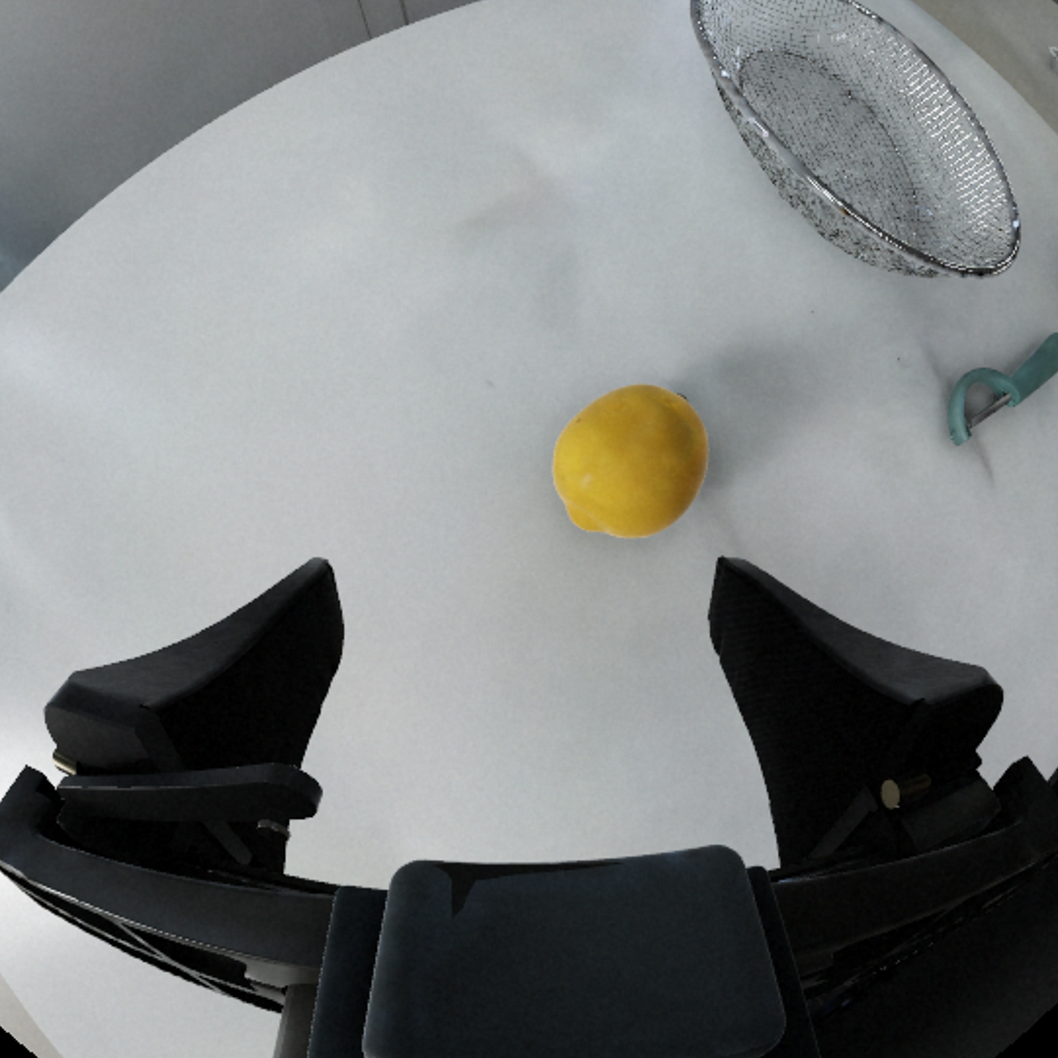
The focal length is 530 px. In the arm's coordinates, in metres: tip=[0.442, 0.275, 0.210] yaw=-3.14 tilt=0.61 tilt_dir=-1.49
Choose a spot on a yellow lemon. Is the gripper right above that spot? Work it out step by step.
Yellow lemon: at (597, 476)
Spot straight below the gripper: (537, 595)
Gap right in the picture ~ 0.022 m
Gap up in the picture ~ 0.042 m
Picture right, in the arm's axes = (cos(yaw), sin(yaw)) = (cos(-3.14), sin(-3.14)) = (-1.000, -0.002)
Picture up, in the arm's axes = (-sin(yaw), cos(yaw)) = (0.002, -1.000)
Move = gap right * picture right + gap up * picture up = 0.022 * (-1.000, -0.002) + 0.042 * (0.002, -1.000) = (-0.022, -0.042) m
Target = tip + move = (0.442, 0.275) + (-0.022, -0.042) = (0.420, 0.233) m
Distance to move = sqrt((-0.022)**2 + (-0.042)**2) = 0.047 m
Lined up (within 0.02 m)? 0.047 >= 0.02, so no
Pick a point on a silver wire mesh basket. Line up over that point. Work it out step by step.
Silver wire mesh basket: at (769, 137)
Spot straight below the gripper: (537, 595)
Gap right in the picture ~ 0.116 m
Gap up in the picture ~ 0.203 m
Picture right, in the arm's axes = (cos(yaw), sin(yaw)) = (cos(-3.14), sin(-3.14)) = (-1.000, -0.002)
Picture up, in the arm's axes = (-sin(yaw), cos(yaw)) = (0.002, -1.000)
Move = gap right * picture right + gap up * picture up = 0.116 * (-1.000, -0.002) + 0.203 * (0.002, -1.000) = (-0.116, -0.203) m
Target = tip + move = (0.442, 0.275) + (-0.116, -0.203) = (0.326, 0.072) m
Distance to move = sqrt((-0.116)**2 + (-0.203)**2) = 0.234 m
Lined up already (within 0.02 m)? 0.234 >= 0.02, so no
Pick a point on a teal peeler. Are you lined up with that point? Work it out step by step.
Teal peeler: at (1055, 354)
Spot straight below the gripper: (537, 595)
Gap right in the picture ~ 0.350 m
Gap up in the picture ~ 0.122 m
Picture right, in the arm's axes = (cos(yaw), sin(yaw)) = (cos(-3.14), sin(-3.14)) = (-1.000, -0.002)
Picture up, in the arm's axes = (-sin(yaw), cos(yaw)) = (0.002, -1.000)
Move = gap right * picture right + gap up * picture up = 0.350 * (-1.000, -0.002) + 0.122 * (0.002, -1.000) = (-0.350, -0.123) m
Target = tip + move = (0.442, 0.275) + (-0.350, -0.123) = (0.092, 0.152) m
Distance to move = sqrt((-0.350)**2 + (-0.123)**2) = 0.371 m
Lined up (within 0.02 m)? 0.371 >= 0.02, so no
